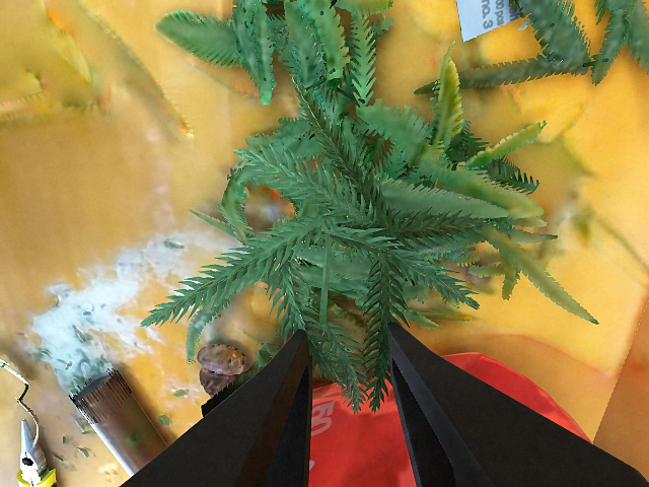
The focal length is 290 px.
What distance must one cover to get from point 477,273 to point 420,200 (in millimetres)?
101

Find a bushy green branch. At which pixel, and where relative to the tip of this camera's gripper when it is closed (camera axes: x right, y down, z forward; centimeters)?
[300, 23], offset (-2.1, -15.0, 3.6)

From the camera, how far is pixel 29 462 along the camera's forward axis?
0.911 ft

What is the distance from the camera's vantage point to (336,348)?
10.8 centimetres

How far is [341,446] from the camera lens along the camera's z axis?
14.7 centimetres

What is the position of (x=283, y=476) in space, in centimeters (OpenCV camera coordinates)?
(-1.2, 6.6, 8.2)

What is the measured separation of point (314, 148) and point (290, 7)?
0.227 feet

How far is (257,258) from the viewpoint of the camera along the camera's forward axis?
9.7cm

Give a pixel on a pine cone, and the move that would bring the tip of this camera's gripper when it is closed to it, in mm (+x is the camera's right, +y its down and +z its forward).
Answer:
[230,361], offset (-82, 56, 111)

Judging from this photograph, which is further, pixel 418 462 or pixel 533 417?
pixel 418 462

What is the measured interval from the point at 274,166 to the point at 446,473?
0.327 ft

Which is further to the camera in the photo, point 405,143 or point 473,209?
point 405,143

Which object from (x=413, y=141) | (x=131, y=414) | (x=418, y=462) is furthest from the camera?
(x=131, y=414)

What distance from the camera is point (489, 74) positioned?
0.549 feet

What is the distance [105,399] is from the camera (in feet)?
0.76

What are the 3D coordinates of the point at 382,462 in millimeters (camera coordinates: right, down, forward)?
(27, 101, 133)

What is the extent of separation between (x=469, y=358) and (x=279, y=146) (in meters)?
0.18

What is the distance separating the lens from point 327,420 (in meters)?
0.17

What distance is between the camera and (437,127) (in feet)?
0.47
